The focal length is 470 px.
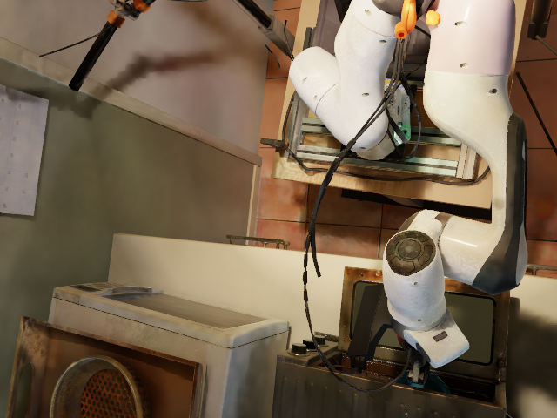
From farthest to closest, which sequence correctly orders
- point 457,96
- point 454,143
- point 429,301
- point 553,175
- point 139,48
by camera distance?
point 553,175
point 139,48
point 454,143
point 429,301
point 457,96

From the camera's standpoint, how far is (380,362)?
103.2 centimetres

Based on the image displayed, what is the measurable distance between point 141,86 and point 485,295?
1.233 m

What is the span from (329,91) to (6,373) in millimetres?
1052

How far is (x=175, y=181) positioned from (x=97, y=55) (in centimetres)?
67.7

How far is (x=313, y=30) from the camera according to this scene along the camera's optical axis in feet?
4.536

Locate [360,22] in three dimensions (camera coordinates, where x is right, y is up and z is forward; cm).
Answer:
(13.8, 31.3, 78.9)

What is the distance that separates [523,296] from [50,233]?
118.0cm

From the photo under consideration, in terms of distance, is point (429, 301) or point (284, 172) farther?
point (284, 172)

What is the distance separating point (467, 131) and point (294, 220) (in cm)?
163.0

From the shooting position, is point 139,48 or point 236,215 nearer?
point 139,48

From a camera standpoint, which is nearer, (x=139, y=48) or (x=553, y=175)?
(x=139, y=48)

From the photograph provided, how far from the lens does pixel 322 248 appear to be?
2173 millimetres

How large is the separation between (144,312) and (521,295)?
2.669ft

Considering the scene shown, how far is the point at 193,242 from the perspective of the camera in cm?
136.1

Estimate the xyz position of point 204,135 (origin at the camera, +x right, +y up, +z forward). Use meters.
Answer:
(-0.298, 0.295, 1.886)

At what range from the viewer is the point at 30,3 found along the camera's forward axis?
1.202 m

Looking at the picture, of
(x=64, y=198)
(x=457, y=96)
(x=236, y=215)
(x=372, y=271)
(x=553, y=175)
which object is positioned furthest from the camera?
(x=236, y=215)

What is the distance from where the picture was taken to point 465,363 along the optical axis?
961 millimetres

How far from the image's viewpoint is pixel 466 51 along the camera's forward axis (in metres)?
0.604

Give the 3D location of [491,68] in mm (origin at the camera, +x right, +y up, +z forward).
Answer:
(274, 181, 605)

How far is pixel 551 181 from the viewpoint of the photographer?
1812mm

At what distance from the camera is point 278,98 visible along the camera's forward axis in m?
2.356
